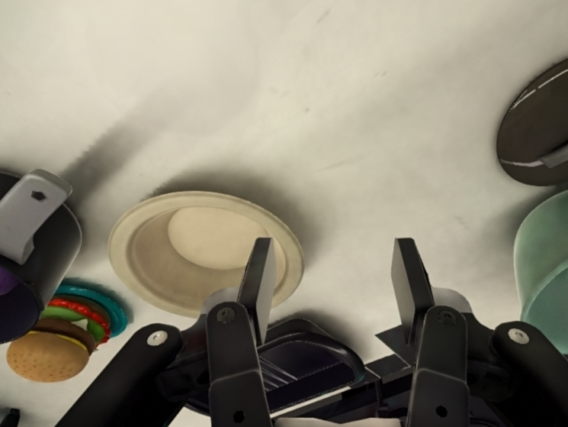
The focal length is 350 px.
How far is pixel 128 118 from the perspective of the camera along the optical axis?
260 millimetres

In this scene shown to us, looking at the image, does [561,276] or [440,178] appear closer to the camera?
[440,178]

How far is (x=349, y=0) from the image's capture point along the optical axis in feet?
0.648

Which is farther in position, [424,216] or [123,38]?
[424,216]

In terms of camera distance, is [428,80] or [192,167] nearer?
[428,80]

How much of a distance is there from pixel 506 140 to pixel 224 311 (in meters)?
0.246

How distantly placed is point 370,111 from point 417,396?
0.205 metres

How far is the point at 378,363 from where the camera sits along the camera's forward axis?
48.5cm

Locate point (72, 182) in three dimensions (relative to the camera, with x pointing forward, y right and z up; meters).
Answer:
(0.301, -0.165, 0.026)

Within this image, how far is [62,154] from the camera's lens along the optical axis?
0.284m

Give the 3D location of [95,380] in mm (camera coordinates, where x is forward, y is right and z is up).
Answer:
(95, -45, -40)

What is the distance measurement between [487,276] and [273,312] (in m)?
0.243

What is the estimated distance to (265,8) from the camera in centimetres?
20.5

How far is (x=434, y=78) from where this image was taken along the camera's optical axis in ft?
0.733

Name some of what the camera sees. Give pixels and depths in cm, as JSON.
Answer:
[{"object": "dark pot lid", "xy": [550, 114], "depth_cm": 22.1}, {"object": "black saucepan", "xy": [9, 223], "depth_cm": 23.3}]

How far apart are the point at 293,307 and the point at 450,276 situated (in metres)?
0.177

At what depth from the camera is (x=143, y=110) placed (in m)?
0.255

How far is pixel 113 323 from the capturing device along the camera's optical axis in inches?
16.54
